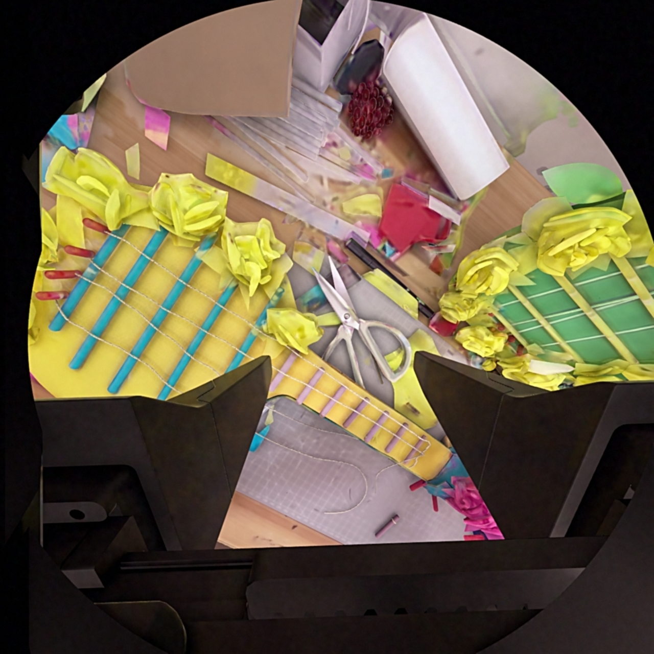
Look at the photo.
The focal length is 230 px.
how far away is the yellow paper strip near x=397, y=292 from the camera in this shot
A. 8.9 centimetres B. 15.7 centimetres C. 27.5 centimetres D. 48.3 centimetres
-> C
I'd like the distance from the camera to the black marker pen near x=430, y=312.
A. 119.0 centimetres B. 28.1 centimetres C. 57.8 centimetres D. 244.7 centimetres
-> B
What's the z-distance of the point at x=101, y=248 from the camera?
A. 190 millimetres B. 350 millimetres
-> A
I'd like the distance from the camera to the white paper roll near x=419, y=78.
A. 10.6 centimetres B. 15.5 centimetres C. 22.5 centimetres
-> C
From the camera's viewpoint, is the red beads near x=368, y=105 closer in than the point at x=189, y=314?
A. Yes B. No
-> B
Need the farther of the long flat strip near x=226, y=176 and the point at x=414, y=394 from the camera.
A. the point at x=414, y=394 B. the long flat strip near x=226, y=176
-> A
